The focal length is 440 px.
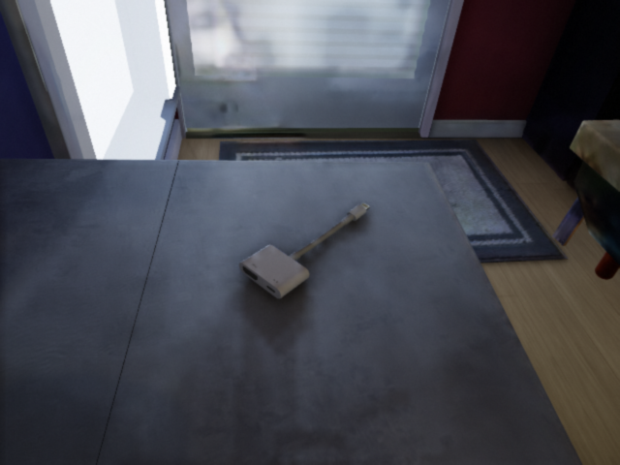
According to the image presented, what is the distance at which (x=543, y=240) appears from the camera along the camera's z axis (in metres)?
1.490

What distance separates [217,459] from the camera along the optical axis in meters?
0.199

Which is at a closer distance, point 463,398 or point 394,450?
point 394,450

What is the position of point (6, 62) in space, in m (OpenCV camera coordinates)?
(-0.405, -0.227, 0.588)

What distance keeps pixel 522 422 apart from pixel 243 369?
144mm

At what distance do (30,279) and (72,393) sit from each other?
91mm

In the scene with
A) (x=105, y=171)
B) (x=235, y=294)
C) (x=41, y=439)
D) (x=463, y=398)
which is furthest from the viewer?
(x=105, y=171)

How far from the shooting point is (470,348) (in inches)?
9.91

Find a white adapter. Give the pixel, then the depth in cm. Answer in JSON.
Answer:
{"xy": [273, 263], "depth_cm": 27.9}

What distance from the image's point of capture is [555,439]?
215 mm

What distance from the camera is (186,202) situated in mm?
336

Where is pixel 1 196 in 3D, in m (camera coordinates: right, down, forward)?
(-0.231, -0.027, 0.330)

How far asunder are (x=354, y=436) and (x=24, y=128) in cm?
64.9

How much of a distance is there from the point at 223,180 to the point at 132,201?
7.2 cm

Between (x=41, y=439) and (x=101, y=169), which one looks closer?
(x=41, y=439)

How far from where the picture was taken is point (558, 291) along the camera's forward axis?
1328 mm

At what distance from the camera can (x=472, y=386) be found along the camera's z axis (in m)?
0.234

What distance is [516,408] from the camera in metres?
0.226
